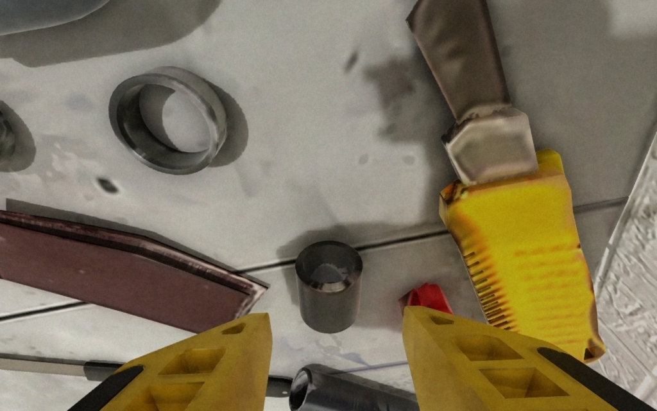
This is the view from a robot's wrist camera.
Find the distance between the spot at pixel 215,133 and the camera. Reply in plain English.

7.8 centimeters, roughly.

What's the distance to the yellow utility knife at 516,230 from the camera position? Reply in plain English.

Approximately 9.8 centimeters.

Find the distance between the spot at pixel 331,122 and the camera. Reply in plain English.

I'd say 8.9 centimeters.

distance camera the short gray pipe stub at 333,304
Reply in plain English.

Roughly 10.0 centimeters.

